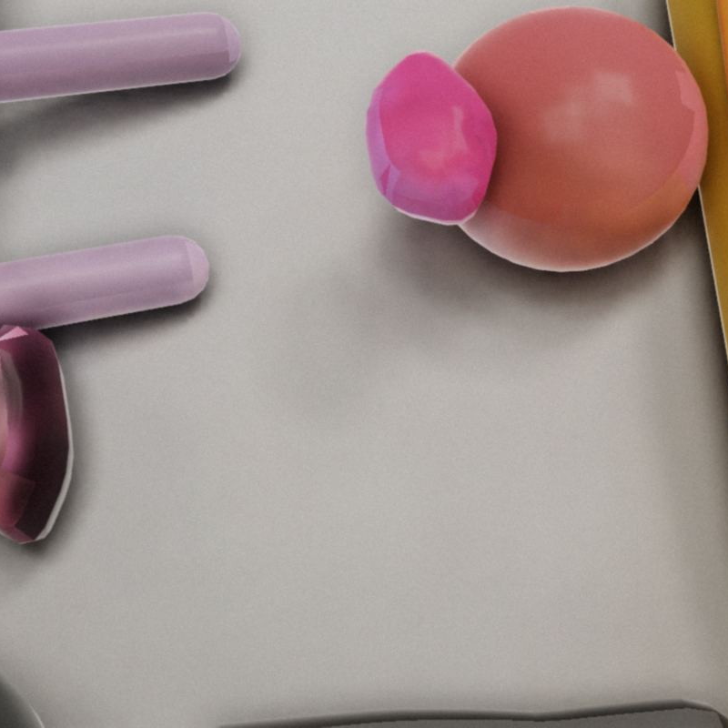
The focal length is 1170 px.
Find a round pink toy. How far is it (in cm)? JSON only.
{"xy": [622, 143], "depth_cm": 19.1}
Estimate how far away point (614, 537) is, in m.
0.202
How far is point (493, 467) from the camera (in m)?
0.207
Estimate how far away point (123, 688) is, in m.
0.196
